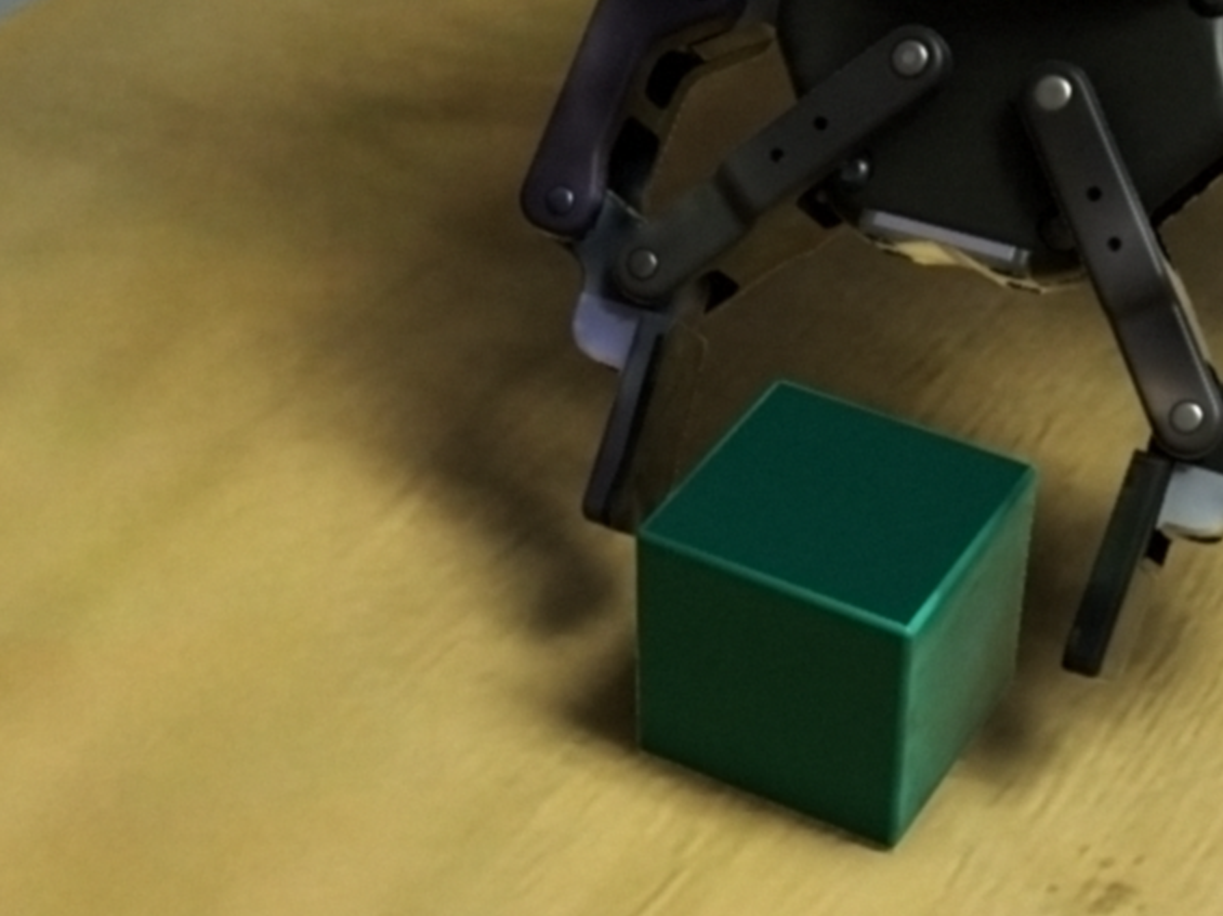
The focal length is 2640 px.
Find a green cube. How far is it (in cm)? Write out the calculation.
Position in the image: (806, 607)
Edge pixels: (759, 796), (889, 416)
Span in pixels = √((889 - 759)² + (796 - 416)²) = 402 px
Physical span ≈ 6.9 cm
Depth = focal length × physical span / span in pixels = 2640 × 6.9 / 402 = 45.3 cm
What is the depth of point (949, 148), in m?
0.442
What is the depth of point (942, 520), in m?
0.436
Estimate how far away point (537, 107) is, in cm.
62.1
